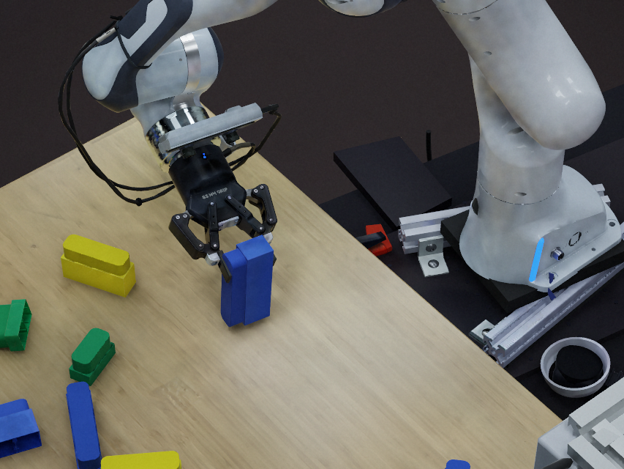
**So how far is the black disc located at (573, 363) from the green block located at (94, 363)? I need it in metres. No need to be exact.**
0.6 m

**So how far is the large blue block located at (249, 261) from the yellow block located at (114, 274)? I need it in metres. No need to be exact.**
0.2 m

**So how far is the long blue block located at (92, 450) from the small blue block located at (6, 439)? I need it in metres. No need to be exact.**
0.1 m

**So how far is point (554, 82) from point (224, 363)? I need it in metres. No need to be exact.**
0.6 m

